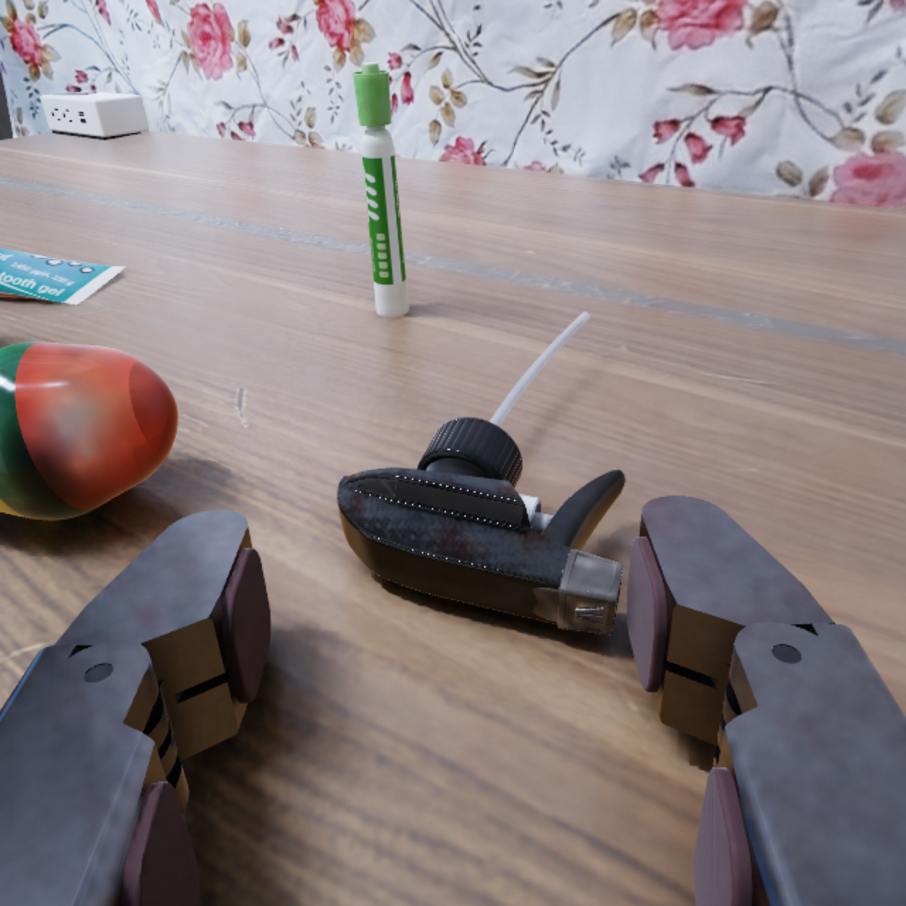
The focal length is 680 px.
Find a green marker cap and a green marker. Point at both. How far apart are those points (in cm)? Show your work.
Green marker cap: pixel (367, 94), depth ≈ 31.8 cm
Green marker: pixel (385, 171), depth ≈ 33.8 cm
Gap in the image plane ≈ 2.9 cm
Depth gap = 33.8 - 31.8 = 2.0 cm
Straight-line distance = √(gap in the image plane² + depth gap²) = √(2.9² + 2.0²) = 3.5 cm
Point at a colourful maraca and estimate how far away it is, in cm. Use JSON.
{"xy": [99, 429], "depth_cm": 21.2}
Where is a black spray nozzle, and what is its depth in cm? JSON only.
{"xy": [518, 552], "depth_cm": 18.4}
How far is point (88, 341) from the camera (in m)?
0.367
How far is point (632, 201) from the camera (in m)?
0.562
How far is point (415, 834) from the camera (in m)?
0.146
